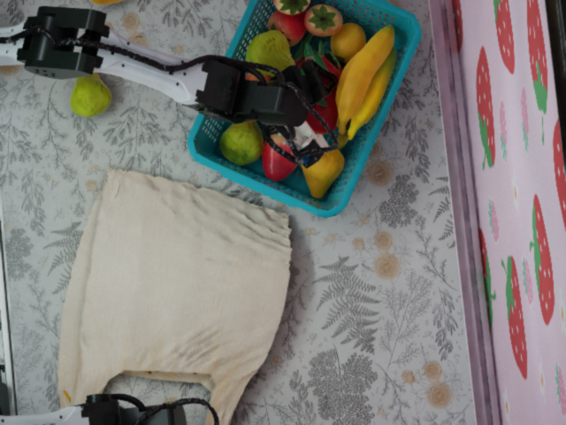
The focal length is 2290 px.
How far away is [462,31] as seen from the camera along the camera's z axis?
357.8cm

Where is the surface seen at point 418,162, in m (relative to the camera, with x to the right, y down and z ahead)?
(0.213, -0.078, 3.585)

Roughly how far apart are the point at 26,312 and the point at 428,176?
660 mm

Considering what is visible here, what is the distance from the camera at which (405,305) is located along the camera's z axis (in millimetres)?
3551

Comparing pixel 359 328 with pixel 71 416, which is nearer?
pixel 71 416

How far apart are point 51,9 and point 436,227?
2.363ft

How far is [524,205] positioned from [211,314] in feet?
2.048

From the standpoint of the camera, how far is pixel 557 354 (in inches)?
112.94

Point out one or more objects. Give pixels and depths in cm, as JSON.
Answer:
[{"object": "cream bag", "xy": [212, 259], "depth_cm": 351.3}, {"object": "green fake guava", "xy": [238, 148], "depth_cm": 353.4}, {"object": "green fake fruit", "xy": [95, 92], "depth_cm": 354.0}]

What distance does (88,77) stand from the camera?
3.564 meters

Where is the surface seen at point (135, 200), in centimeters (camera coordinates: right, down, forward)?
(-22.9, -1.9, 355.1)

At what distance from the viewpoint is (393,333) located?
3545 millimetres

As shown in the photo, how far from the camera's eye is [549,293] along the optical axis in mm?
2898

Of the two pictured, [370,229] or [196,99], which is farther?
[370,229]

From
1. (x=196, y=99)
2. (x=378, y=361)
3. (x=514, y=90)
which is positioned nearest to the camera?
(x=514, y=90)

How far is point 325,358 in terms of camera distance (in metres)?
3.539

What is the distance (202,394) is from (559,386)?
80.5 centimetres

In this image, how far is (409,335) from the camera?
3.545 meters
